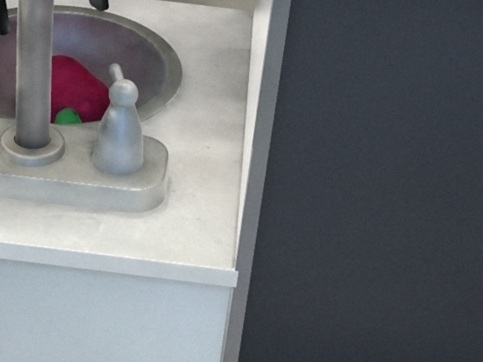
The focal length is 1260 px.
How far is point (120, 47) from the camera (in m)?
0.90
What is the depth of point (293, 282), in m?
0.70
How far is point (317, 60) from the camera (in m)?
0.62
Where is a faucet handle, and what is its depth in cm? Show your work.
Position in the image: (124, 155)
Opposite edges: (117, 64), (117, 173)
Span in the image = 173 − 64 = 109 px
Actual span ≈ 6.4 cm
Distance = focal length × actual span ÷ span in the image = 1260 × 6.4 ÷ 109 = 74.0 cm
